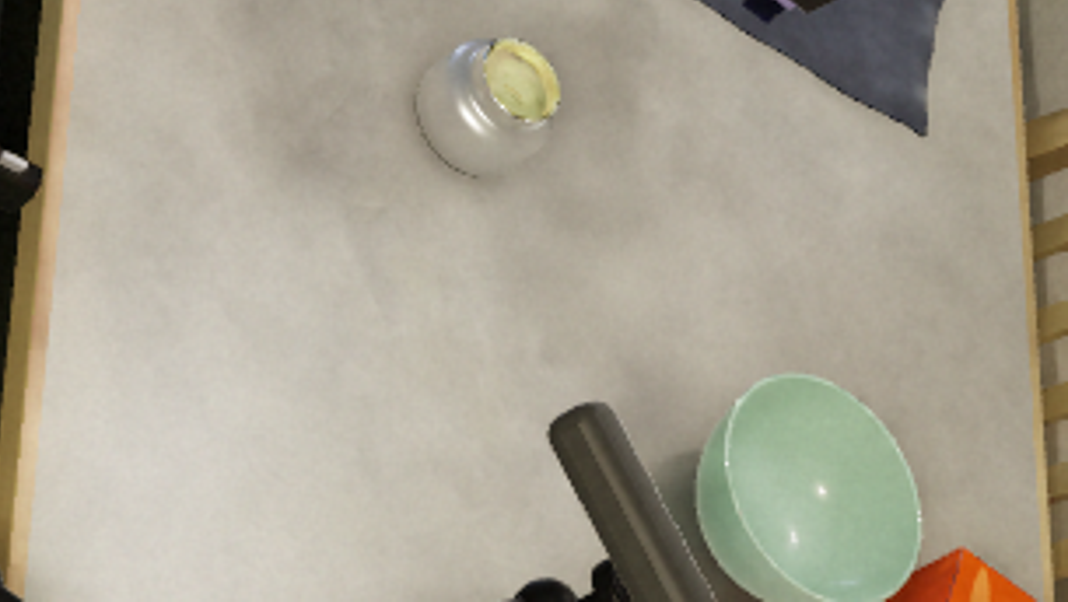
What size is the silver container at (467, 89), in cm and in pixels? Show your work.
True size ≈ 9.1 cm
Opposite edges: (437, 155), (540, 52)
Size in the image = √((540 − 437)² + (155 − 52)²) = 146 px
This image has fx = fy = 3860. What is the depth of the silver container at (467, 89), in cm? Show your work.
Depth = focal length × true size ÷ size in the image = 3860 × 9.1 ÷ 146 = 240.6 cm
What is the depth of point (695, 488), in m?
2.394
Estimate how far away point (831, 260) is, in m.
2.548
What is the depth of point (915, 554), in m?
2.361
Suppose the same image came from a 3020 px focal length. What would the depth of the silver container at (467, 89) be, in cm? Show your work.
Depth = focal length × true size ÷ size in the image = 3020 × 9.1 ÷ 146 = 188.2 cm
